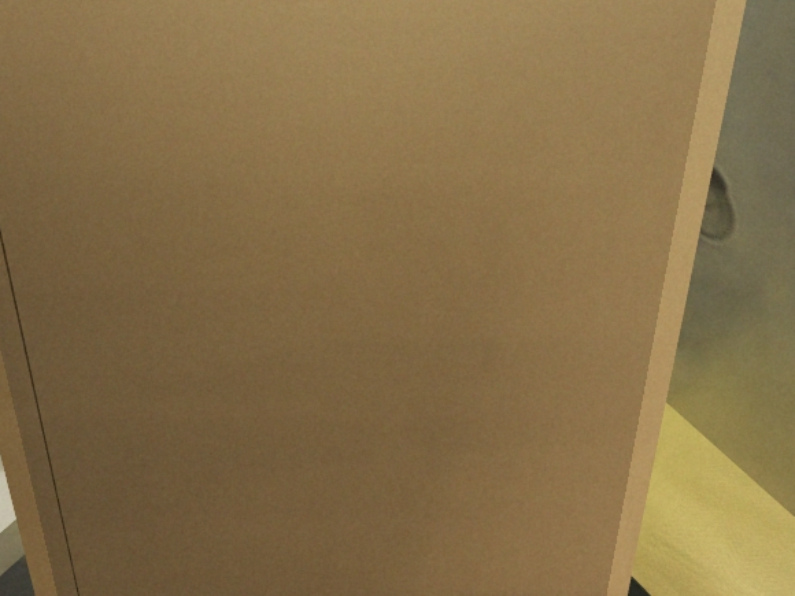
Operator: Does pixel (725, 137) appear on the left or right relative to the tool tip?
Robot: With the gripper as reference, pixel (725, 137) sits to the right.
Operator: how far till the fingertips are even with pixel (725, 137)
Robot: Ignoring sideways offset, pixel (725, 137) is ahead of the fingertips along the gripper's axis by 190 mm.
